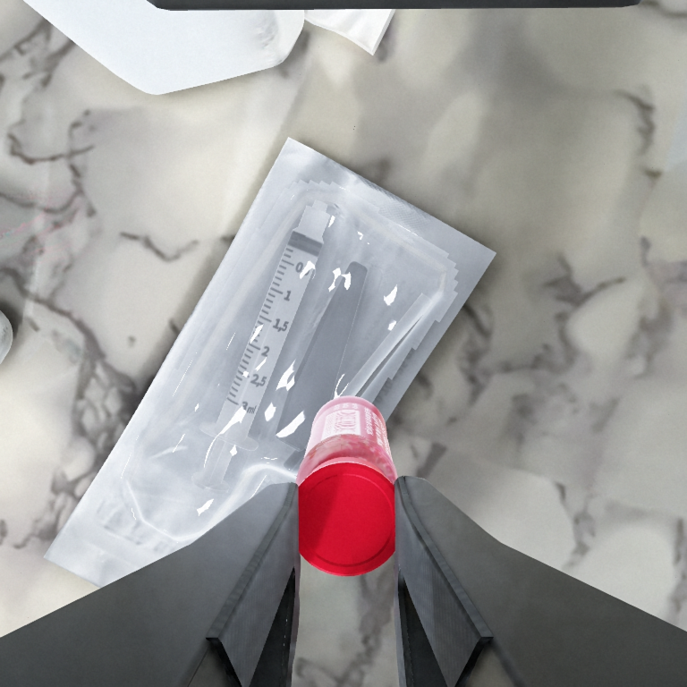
### Compute the depth difference, the surface at x=332, y=515 minus the surface at x=247, y=574. Answer in centimeters.
4.4 centimeters

### Okay, how far behind the surface at x=259, y=615 does the surface at x=340, y=497 sit in centimeters?
4.1 centimeters

### Of the surface at x=218, y=612 and the red vial cap near x=344, y=521, is the latter farther from the camera? True or false?
true

### Would you say the surface at x=119, y=14 is behind the surface at x=191, y=563, depth-wise, from the camera's view? True or false?
true

### Could you tell me how far apart the surface at x=247, y=574 and the surface at x=332, y=515 really are in centimeters?
4.5 centimeters

### What's the straight distance from the red vial cap near x=344, y=521 over to the surface at x=191, y=563 in centimeters?
4.4 centimeters

